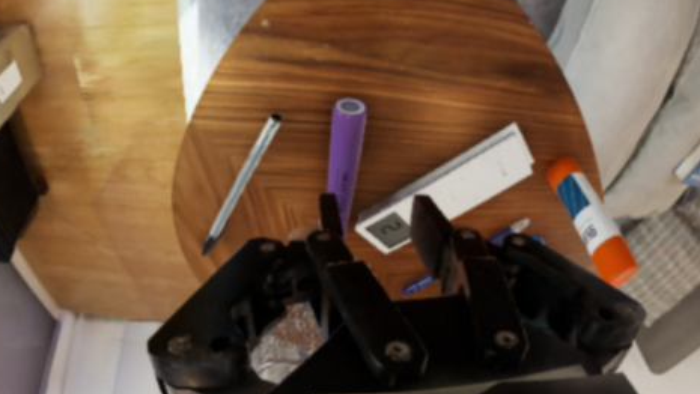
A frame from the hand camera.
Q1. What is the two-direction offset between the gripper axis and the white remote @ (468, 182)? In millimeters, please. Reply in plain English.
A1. Aligning the claw with the white remote @ (468, 182) in the gripper frame takes 80 mm right and 13 mm down.

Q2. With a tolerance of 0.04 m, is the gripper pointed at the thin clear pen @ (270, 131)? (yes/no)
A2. no

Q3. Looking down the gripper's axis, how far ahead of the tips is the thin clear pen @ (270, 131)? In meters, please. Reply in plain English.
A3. Moving straight along its axis, the tool tip reaches the level of the thin clear pen @ (270, 131) after 0.06 m.

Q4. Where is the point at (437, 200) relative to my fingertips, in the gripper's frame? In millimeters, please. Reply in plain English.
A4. The TCP reaches the point at (437, 200) after a tool-frame translation of 60 mm right, 29 mm down and 77 mm forward.

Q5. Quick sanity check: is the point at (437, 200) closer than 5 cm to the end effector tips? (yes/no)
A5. no

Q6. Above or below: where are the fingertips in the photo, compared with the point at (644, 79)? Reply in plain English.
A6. In the photo, the fingertips are below the point at (644, 79).

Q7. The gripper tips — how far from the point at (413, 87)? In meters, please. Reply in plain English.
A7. Measured at the fingertips, my distance to the point at (413, 87) is 0.09 m.

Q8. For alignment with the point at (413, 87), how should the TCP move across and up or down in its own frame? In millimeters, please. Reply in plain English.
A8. In the tool frame, pointing the fingers straight at the point at (413, 87) calls for a shift of 32 mm right and 49 mm up.

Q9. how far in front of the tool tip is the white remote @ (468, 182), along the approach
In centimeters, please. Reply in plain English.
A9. Moving straight along its axis, the tool tip reaches the level of the white remote @ (468, 182) after 7 cm.

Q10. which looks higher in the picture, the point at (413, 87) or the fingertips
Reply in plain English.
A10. The point at (413, 87) is higher in the picture.

